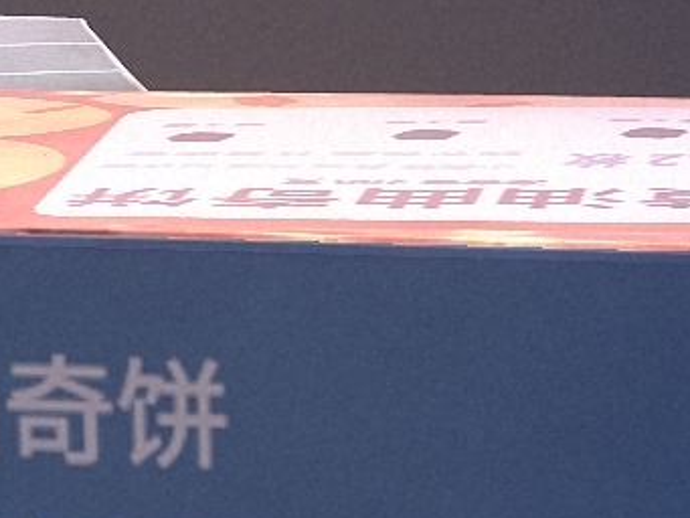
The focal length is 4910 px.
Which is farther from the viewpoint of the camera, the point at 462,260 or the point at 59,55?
the point at 59,55

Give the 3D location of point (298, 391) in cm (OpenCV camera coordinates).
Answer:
(-0.5, 1.4, 50.1)

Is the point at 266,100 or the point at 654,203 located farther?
the point at 266,100

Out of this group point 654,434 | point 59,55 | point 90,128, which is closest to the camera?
point 654,434

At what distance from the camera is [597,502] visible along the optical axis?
0.497 m

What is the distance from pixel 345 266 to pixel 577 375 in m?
0.026

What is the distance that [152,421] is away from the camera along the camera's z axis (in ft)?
1.656

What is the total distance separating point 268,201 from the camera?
519mm

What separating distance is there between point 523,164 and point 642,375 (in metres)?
0.051

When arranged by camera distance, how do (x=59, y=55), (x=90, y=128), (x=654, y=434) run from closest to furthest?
(x=654, y=434) → (x=90, y=128) → (x=59, y=55)

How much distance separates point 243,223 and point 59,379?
0.98 inches

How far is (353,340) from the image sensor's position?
499 mm

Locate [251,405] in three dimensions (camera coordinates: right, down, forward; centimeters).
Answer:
(-1.0, 1.5, 50.2)

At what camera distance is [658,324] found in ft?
1.617

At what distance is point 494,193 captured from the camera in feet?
1.714

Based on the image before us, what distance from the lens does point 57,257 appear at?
503 millimetres

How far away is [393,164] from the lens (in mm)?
540

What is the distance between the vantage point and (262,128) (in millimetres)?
565

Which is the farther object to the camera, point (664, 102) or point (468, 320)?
point (664, 102)

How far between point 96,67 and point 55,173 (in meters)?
0.399

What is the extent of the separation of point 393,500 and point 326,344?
1.7cm

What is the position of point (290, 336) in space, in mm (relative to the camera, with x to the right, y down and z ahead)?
(-6, 8, 500)
